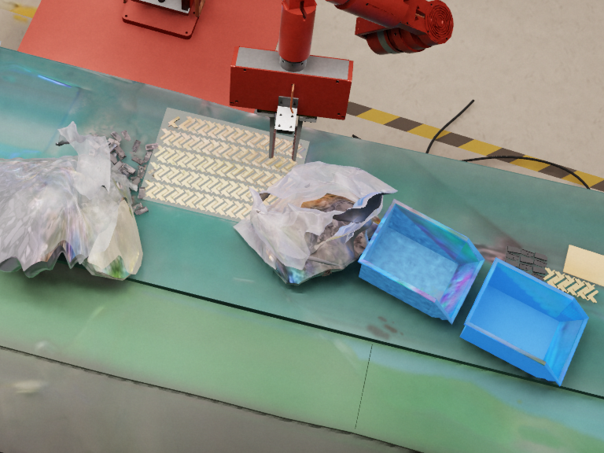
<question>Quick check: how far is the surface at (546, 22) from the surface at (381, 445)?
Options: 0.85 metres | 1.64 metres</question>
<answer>1.64 metres</answer>
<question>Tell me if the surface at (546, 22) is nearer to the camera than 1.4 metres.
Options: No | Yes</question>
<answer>No</answer>
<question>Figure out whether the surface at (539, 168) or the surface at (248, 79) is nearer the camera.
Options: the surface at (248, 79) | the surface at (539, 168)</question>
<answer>the surface at (248, 79)</answer>
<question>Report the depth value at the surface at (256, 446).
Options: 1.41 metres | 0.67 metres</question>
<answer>1.41 metres</answer>
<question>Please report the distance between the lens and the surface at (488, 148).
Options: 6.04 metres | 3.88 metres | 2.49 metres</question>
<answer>2.49 metres</answer>
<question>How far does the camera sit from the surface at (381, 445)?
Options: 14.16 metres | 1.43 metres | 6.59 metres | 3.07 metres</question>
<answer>1.43 metres</answer>
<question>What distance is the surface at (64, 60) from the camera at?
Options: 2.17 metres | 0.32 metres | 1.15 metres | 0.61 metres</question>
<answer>2.17 metres</answer>
